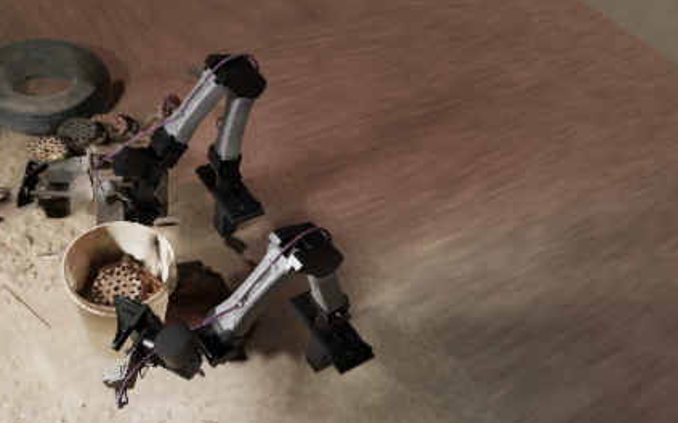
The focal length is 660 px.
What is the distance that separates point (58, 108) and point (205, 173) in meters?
0.559

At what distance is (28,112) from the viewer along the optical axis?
1943 millimetres

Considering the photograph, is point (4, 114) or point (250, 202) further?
point (4, 114)

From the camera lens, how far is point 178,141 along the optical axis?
5.047 ft

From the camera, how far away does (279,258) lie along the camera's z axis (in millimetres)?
1183

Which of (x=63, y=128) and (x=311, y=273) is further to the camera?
(x=63, y=128)

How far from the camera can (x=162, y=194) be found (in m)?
1.841

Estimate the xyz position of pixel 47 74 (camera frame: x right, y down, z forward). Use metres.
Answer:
(-1.004, -0.473, 2.198)

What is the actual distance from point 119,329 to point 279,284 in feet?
1.026

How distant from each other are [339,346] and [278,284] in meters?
0.394

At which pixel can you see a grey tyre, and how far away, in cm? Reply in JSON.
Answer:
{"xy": [90, 85], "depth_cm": 206.9}

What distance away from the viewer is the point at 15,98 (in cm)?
195.8

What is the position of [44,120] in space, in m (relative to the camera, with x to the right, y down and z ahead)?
(-0.907, -0.280, 1.962)

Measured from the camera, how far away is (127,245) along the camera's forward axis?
1.599m

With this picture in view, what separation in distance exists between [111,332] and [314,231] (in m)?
0.579

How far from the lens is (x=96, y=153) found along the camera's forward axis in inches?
69.77

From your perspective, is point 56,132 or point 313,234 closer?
point 313,234

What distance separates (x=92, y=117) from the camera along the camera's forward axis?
2.066 metres

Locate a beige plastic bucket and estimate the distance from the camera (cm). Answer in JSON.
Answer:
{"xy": [98, 324], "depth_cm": 145.0}
